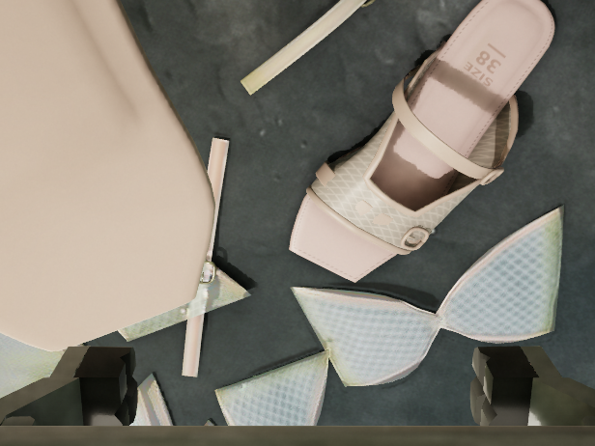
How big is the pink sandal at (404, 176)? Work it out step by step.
Real span: about 24.7 cm
Endpoints: (320, 266), (553, 18)
Span in pixels = sqrt((553 - 320)^2 + (266 - 18)^2) = 340 px
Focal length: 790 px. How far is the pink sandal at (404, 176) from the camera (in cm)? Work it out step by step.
Distance = focal length * real span / span in pixels = 790 * 24.7 / 340 = 57.4 cm
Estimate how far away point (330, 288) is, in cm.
62.6
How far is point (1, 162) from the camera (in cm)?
22.0
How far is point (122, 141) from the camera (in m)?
0.230
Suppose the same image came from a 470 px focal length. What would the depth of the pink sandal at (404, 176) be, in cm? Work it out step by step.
Distance = focal length * real span / span in pixels = 470 * 24.7 / 340 = 34.1 cm
